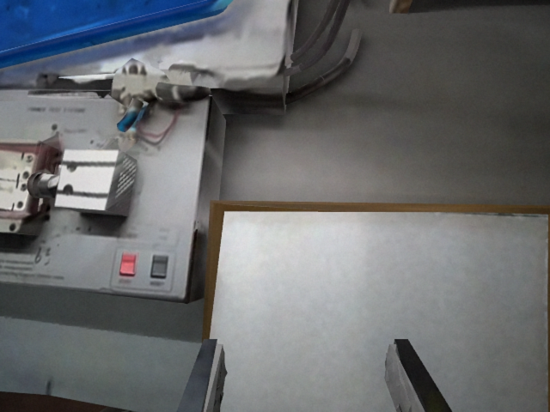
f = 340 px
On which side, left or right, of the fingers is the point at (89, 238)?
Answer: left
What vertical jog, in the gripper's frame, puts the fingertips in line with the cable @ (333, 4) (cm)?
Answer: 13.7 centimeters up
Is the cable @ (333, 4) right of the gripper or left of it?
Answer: right
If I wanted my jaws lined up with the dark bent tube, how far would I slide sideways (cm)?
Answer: 7.3 centimeters right
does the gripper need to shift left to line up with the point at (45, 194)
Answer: yep
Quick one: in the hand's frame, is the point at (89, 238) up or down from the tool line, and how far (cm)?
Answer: 4.2 centimeters down
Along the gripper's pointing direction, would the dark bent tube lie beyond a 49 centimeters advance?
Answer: nope
